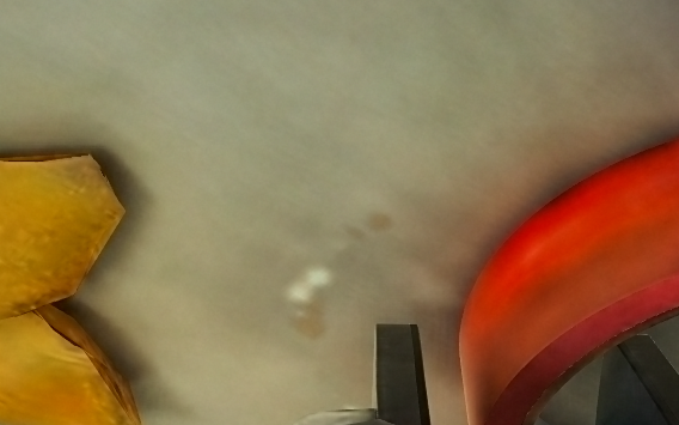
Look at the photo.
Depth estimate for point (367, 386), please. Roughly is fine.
Estimated at 19 centimeters.
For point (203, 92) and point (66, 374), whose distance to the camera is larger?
The more distant is point (66, 374).
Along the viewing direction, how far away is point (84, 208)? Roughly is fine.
Depth: 15 centimeters.
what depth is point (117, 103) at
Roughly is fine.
15 centimeters or so.
